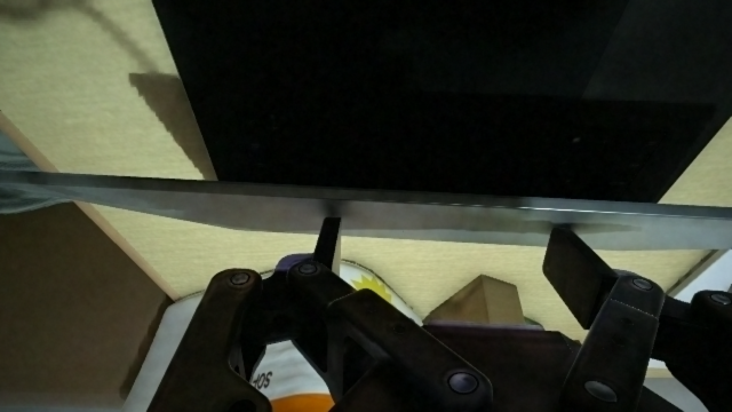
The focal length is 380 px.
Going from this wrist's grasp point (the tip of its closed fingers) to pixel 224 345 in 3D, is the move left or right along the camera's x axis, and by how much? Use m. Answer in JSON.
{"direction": "left", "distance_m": 0.064}

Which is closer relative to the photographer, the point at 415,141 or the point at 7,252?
the point at 415,141

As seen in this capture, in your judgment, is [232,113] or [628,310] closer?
[628,310]

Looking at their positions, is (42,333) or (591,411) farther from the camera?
(42,333)

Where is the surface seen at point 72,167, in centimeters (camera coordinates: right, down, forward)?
(-24.8, -3.2, 32.1)

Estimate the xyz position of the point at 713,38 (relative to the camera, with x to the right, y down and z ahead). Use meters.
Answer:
(0.186, -0.090, 0.204)

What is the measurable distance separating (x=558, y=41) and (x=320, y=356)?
8.05 inches

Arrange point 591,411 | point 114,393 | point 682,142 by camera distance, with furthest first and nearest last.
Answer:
point 114,393 > point 682,142 > point 591,411

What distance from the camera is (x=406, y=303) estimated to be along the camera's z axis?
46.3cm

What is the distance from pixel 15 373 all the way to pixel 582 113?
81.1 cm

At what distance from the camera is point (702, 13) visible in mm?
195

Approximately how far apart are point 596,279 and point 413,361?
0.081 metres

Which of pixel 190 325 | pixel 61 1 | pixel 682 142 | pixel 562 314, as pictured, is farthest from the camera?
pixel 562 314

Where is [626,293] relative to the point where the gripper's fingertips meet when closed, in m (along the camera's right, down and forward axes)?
(0.040, 0.015, -0.063)

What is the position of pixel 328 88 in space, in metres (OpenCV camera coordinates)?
(-0.023, -0.073, 0.238)

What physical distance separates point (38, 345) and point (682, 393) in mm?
990

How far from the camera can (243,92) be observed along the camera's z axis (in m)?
0.243

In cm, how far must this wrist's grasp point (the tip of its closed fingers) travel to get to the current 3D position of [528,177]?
14.6

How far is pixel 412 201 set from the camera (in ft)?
0.375

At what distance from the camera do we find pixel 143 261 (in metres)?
0.425

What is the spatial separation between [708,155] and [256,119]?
0.325 m

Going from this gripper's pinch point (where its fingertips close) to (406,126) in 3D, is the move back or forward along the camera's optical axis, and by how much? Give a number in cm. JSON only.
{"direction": "forward", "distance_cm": 8.4}

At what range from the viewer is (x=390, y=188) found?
298 mm

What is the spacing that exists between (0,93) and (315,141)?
0.226 m

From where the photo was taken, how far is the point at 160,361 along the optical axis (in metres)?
0.426

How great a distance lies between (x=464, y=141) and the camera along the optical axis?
0.857 feet

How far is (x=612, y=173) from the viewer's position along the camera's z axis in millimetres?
276
